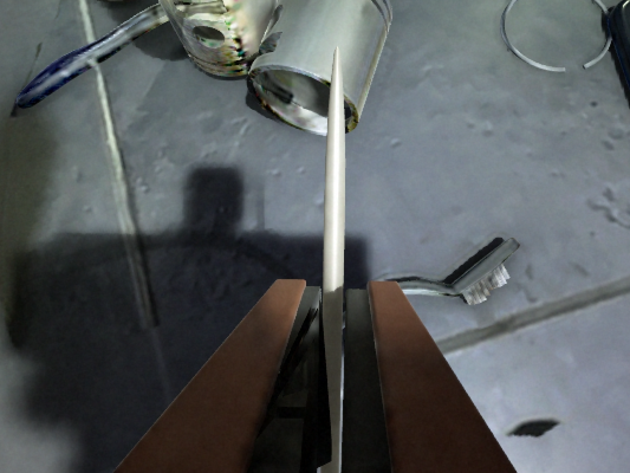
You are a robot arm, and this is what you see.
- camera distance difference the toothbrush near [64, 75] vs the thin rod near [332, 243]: 186 mm
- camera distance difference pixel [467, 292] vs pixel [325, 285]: 137 mm
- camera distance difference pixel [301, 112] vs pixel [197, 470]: 210 mm
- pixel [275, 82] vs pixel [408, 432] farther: pixel [275, 82]
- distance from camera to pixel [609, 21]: 234 mm
